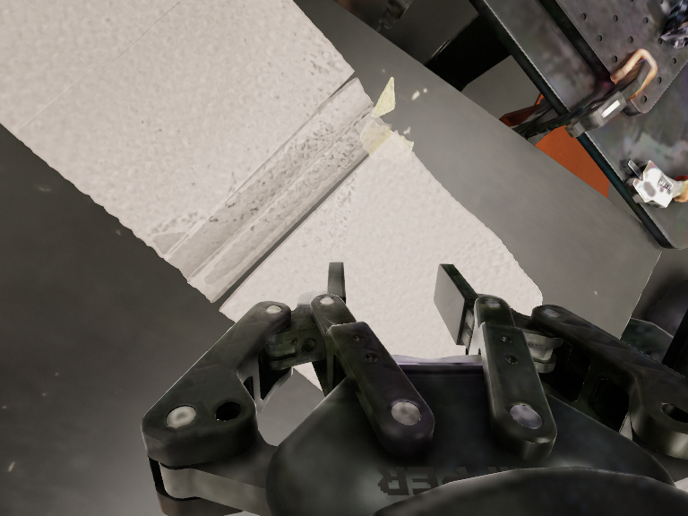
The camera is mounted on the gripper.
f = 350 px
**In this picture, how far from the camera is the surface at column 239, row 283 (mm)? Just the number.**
292

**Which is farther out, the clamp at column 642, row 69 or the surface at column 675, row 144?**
surface at column 675, row 144

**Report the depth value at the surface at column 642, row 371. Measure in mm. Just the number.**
95

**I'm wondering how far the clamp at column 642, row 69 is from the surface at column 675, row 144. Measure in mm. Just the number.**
114

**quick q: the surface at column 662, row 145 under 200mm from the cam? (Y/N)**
N

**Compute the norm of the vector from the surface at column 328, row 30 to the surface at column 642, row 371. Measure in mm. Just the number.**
309

